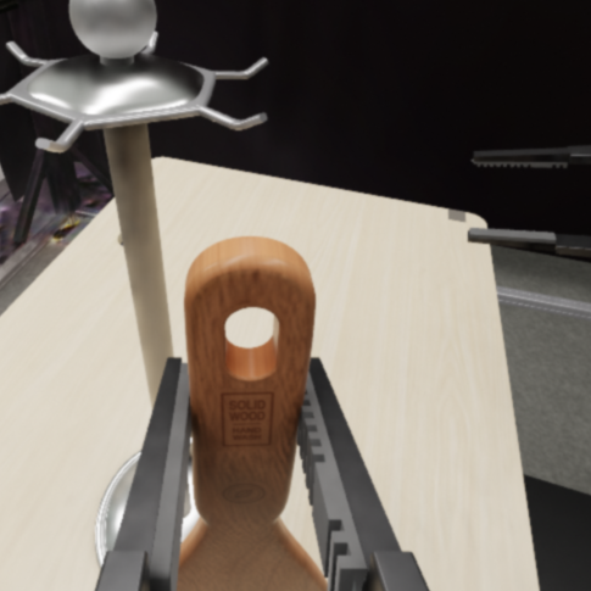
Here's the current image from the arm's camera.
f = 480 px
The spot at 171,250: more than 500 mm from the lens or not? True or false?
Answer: True.
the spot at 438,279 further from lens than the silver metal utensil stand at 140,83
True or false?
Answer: True.
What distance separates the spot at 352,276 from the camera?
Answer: Close to 70.4 cm.
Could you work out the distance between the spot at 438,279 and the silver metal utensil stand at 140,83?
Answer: Somewhere around 61.2 cm.
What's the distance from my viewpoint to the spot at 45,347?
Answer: About 55.3 cm from the camera.
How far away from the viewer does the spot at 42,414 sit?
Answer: 49.7 cm.
